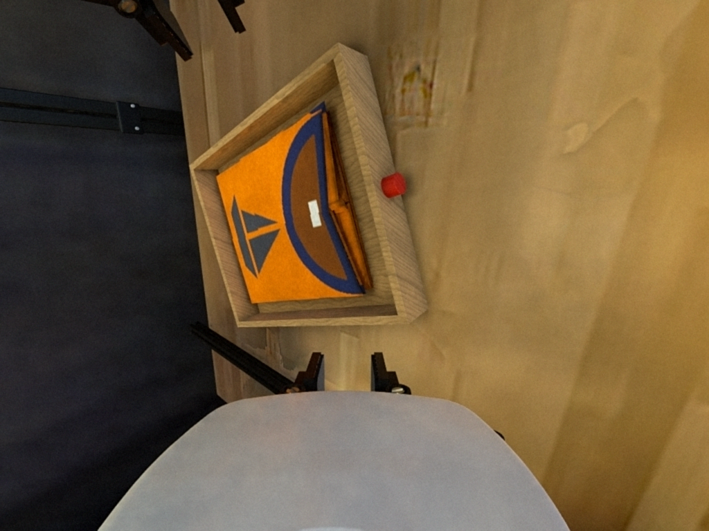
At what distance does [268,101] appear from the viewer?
0.995ft

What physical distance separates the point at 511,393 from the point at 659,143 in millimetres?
199

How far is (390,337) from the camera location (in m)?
0.33

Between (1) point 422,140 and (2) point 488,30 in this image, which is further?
(1) point 422,140

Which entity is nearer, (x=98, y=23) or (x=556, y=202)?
(x=556, y=202)

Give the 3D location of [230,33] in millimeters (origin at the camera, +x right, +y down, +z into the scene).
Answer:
(-146, -274, 371)

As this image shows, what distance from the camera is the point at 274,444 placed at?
86mm

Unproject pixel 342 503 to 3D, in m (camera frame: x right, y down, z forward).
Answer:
(-0.003, 0.049, 0.065)

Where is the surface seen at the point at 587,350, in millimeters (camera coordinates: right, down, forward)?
(164, 60, 222)

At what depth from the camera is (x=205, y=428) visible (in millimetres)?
101

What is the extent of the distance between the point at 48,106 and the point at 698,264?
0.74m

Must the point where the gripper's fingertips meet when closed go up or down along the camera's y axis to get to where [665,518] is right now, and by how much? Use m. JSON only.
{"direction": "down", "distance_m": 0.105}

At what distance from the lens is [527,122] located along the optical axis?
21.3cm

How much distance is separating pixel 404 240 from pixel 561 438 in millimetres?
198

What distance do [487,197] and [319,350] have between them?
27.3 centimetres

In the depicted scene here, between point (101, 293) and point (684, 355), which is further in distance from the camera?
point (101, 293)

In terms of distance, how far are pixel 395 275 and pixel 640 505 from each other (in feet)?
0.78

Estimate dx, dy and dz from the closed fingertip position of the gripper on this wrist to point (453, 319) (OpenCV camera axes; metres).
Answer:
(0.092, -0.021, 0.079)

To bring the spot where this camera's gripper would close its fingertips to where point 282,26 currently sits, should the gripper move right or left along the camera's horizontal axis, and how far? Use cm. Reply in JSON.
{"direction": "left", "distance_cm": 6.9}

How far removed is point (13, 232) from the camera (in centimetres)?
49.0

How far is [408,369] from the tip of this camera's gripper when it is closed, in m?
0.14

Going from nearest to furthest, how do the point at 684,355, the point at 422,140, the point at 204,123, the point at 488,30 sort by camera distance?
the point at 684,355
the point at 488,30
the point at 422,140
the point at 204,123

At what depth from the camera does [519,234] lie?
0.759 ft

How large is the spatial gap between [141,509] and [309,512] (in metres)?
0.04

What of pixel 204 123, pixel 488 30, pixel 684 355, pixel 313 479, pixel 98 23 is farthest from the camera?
pixel 98 23

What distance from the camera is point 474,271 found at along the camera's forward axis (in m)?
0.26

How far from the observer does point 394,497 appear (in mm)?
67
